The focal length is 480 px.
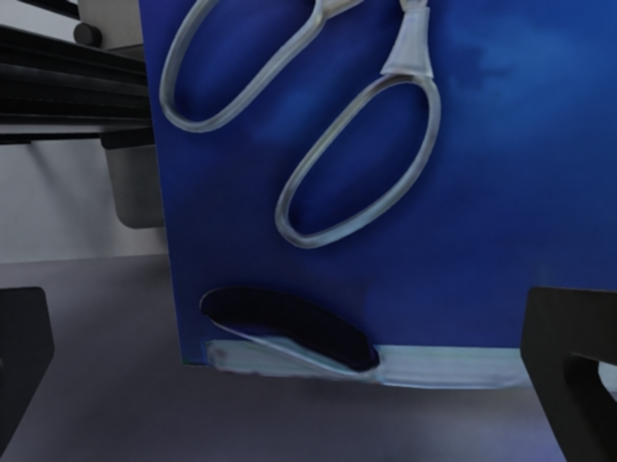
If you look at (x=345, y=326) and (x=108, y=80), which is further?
(x=108, y=80)

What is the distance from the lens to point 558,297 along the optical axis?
0.253 ft

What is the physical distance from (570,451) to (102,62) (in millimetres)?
671

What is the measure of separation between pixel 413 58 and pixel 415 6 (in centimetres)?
1.9

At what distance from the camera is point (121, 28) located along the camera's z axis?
0.839 metres

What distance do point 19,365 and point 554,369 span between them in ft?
0.292

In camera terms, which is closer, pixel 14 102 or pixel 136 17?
pixel 14 102

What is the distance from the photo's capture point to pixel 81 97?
23.41 inches

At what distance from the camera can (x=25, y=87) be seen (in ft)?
1.667

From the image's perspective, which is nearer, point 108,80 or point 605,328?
point 605,328

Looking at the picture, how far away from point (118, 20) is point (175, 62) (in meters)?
0.746

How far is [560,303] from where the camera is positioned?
0.077 m

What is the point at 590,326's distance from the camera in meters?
0.069

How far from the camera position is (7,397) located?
0.077 m

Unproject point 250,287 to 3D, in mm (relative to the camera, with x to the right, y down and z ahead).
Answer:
(-29, 28, 235)

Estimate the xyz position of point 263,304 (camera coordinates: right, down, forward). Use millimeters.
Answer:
(-22, 36, 234)

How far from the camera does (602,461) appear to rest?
0.067 meters

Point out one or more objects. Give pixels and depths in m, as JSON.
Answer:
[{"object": "grey scissors", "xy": [406, 66], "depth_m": 0.188}]
